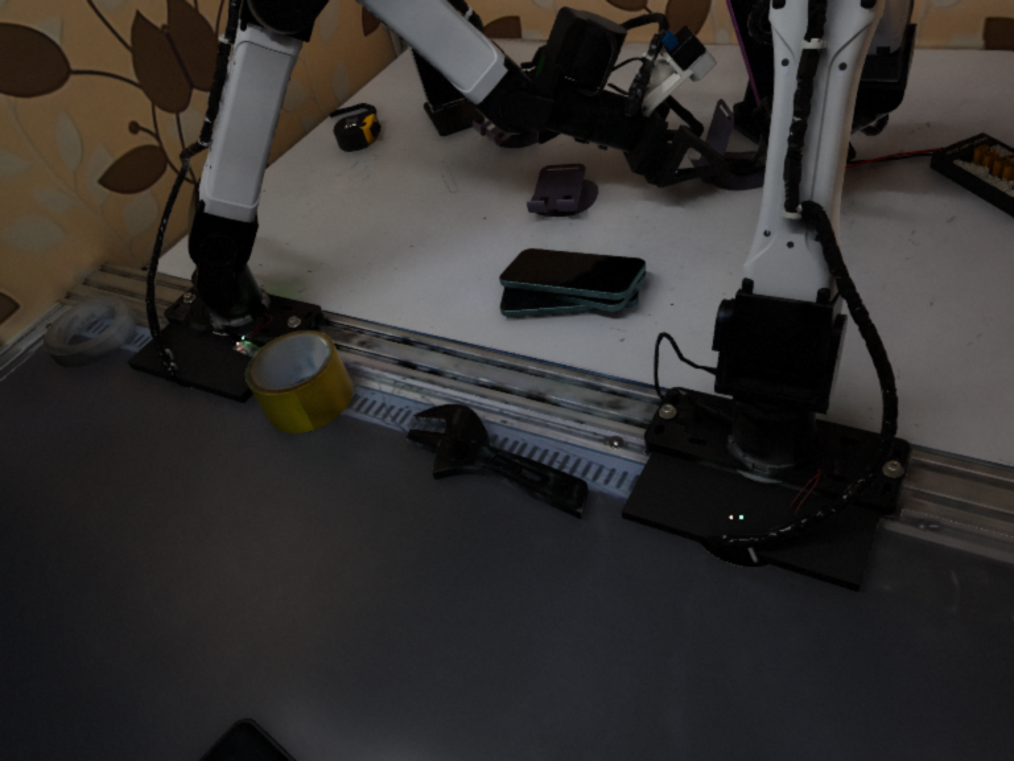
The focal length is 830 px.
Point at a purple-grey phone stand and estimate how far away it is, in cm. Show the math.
Location: (580, 196)
Opposite edges: (535, 190), (598, 190)
Apparent span = 598 - 535 = 63 px
Real span: about 8.0 cm
Depth = focal length * real span / apparent span = 830 * 8.0 / 63 = 105.4 cm
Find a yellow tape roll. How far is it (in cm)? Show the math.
Location: (317, 353)
Opposite edges: (258, 402), (341, 361)
Apparent span = sqrt((341 - 258)^2 + (402 - 361)^2) = 93 px
Real span: about 8.9 cm
Depth = focal length * real span / apparent span = 830 * 8.9 / 93 = 79.4 cm
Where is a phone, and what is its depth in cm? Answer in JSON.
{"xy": [565, 274], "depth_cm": 86.8}
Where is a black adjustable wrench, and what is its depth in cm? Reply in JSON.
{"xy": [462, 440], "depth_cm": 75.0}
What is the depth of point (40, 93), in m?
1.01
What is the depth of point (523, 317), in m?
0.88
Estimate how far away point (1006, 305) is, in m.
0.75
